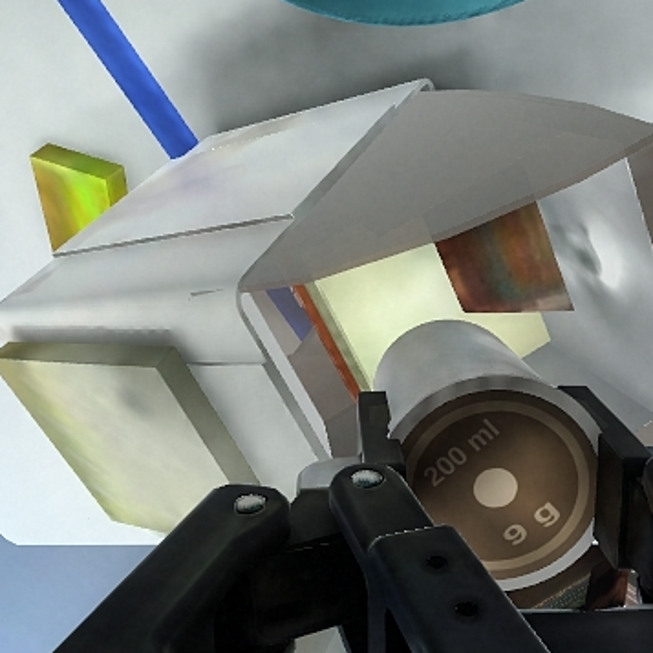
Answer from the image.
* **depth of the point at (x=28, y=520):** 80 centimetres
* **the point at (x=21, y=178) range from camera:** 43 centimetres
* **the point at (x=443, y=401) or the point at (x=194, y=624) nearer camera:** the point at (x=194, y=624)
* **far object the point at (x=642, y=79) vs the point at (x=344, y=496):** the point at (x=642, y=79)
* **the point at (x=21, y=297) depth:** 25 centimetres
